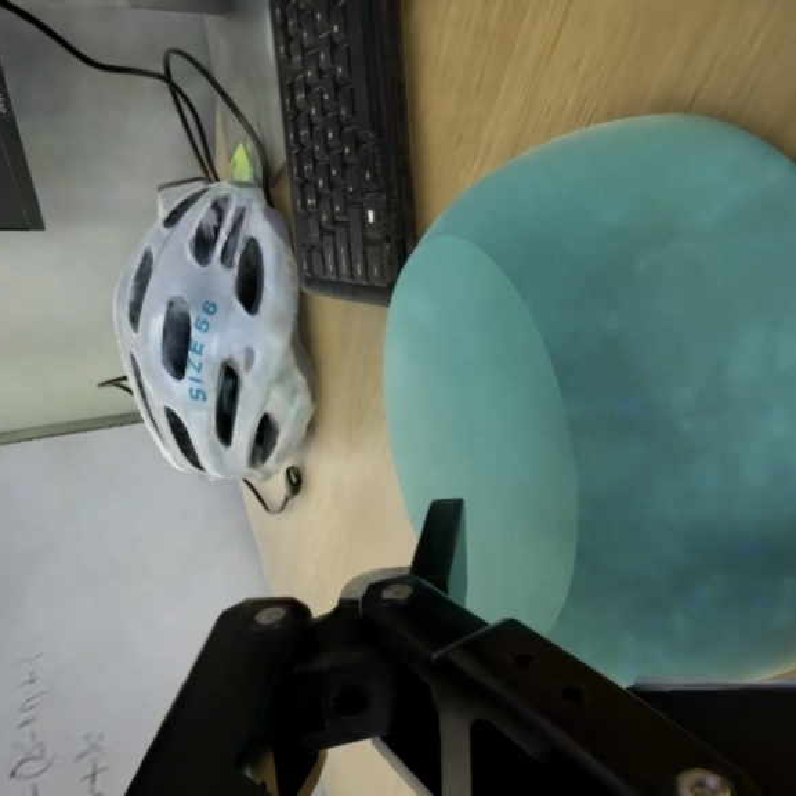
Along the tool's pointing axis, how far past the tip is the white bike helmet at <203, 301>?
0.357 m
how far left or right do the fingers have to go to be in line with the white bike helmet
left by 0.259 m
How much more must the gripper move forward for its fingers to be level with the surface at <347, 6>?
0.219 m
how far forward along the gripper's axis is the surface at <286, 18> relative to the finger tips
0.288 m
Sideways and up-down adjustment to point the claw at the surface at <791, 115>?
right by 0.032 m / up by 0.089 m
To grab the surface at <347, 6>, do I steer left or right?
left
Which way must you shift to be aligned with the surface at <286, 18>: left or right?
left
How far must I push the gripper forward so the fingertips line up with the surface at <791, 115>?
0.027 m
